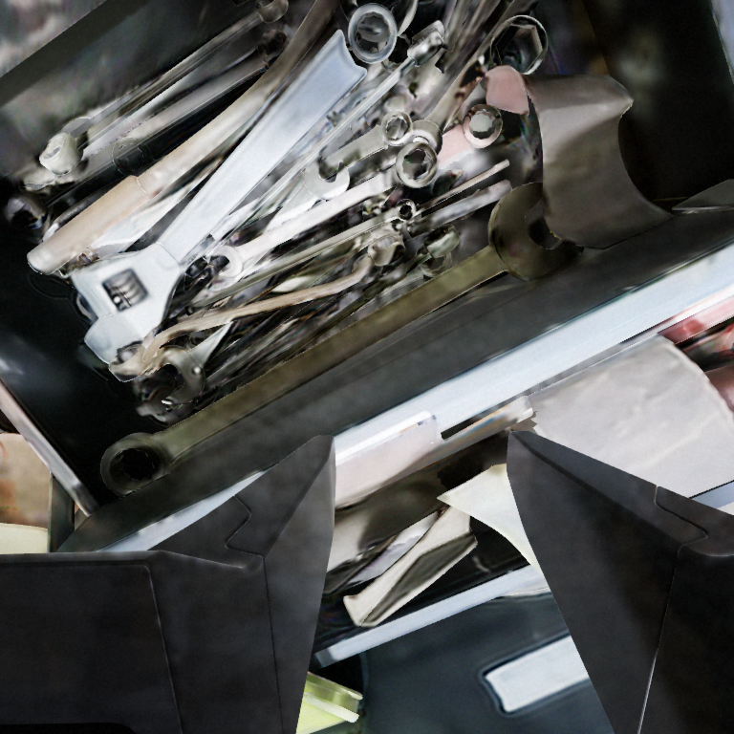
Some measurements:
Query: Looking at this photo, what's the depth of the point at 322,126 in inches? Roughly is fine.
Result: 11
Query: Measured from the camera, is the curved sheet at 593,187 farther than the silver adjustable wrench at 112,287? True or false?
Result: False
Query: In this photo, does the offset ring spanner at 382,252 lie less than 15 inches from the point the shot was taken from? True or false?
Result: True
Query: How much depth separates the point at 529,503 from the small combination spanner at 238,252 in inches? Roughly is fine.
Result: 7
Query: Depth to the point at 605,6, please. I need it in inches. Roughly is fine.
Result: 10
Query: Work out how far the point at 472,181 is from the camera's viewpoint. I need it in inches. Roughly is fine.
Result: 10
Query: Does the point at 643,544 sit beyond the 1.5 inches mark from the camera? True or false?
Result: True
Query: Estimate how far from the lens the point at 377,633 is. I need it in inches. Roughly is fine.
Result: 8
